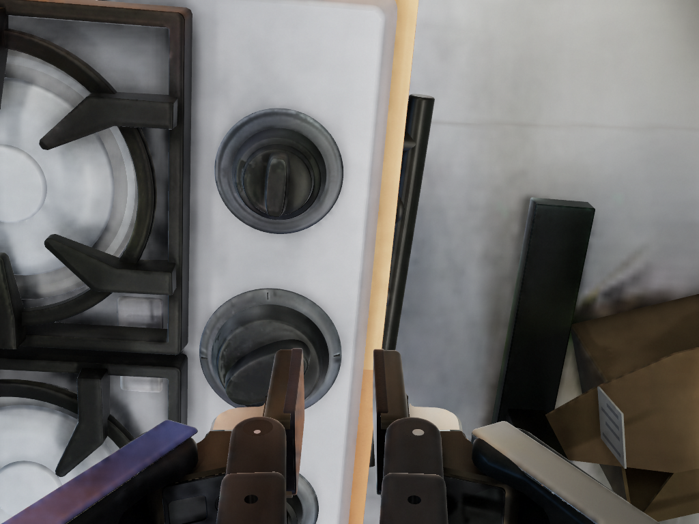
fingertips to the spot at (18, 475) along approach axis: 107 millimeters
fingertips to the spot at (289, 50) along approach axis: 119 millimeters
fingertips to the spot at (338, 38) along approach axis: 119 millimeters
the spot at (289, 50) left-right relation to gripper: Left
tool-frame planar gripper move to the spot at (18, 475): 142 millimeters to the left and 103 millimeters down
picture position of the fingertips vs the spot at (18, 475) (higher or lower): Higher
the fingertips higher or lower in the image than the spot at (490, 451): Higher
